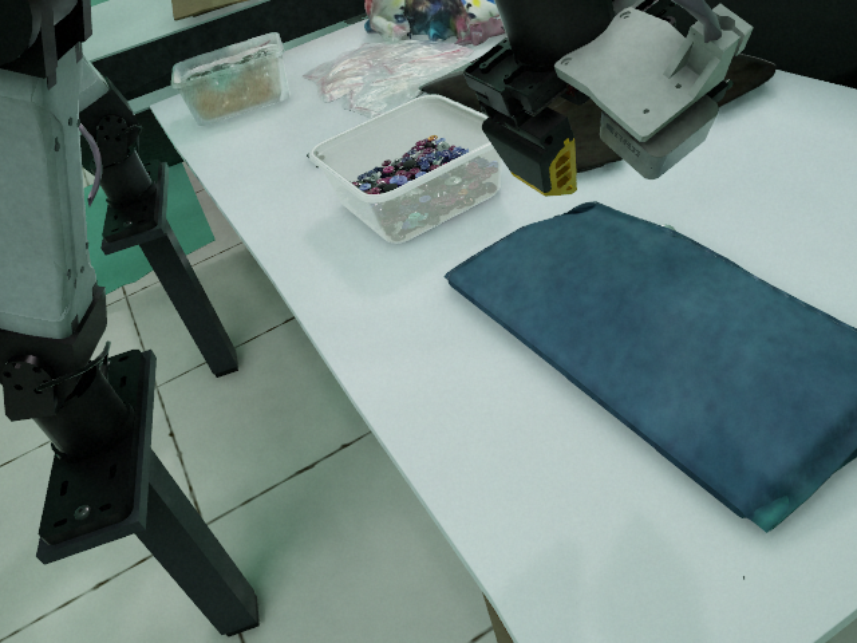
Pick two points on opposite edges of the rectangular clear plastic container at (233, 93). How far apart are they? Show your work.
True size ≈ 17.1 cm
Edge pixels: (182, 96), (283, 64)
Size in pixels = √((283 - 182)² + (96 - 64)²) = 106 px
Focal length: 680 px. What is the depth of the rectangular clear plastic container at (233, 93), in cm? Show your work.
Distance from the camera = focal length × true size / size in pixels = 680 × 17.1 / 106 = 109.7 cm
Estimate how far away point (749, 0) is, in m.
1.058
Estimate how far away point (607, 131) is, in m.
0.346
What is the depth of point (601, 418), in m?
0.501
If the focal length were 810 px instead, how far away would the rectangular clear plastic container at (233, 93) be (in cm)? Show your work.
Distance from the camera = focal length × true size / size in pixels = 810 × 17.1 / 106 = 130.7 cm
